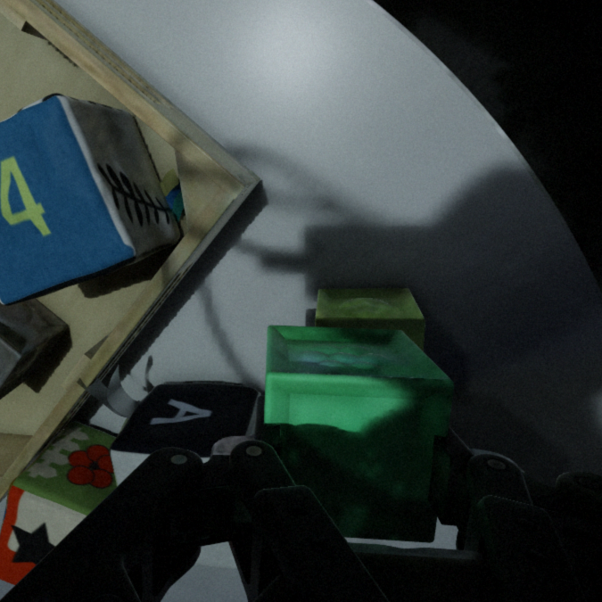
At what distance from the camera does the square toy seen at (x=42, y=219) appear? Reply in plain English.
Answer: From where the picture was taken, the square toy seen at (x=42, y=219) is about 7.7 in away.
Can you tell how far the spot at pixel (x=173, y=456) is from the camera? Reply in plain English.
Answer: In camera coordinates, the spot at pixel (x=173, y=456) has a depth of 4.3 in.
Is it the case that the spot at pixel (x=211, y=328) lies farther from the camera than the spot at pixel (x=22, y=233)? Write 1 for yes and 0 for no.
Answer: 1
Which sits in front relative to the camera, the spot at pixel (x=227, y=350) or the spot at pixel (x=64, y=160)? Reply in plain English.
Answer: The nearer to the camera, of the spot at pixel (x=227, y=350) and the spot at pixel (x=64, y=160), is the spot at pixel (x=64, y=160).
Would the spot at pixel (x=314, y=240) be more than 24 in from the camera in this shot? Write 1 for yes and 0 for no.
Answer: 0
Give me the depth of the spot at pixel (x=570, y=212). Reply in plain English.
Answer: In camera coordinates, the spot at pixel (x=570, y=212) has a depth of 38.7 in.
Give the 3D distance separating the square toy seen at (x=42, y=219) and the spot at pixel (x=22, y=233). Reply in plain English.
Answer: A string stretched from the square toy seen at (x=42, y=219) to the spot at pixel (x=22, y=233) would measure 0.6 in.
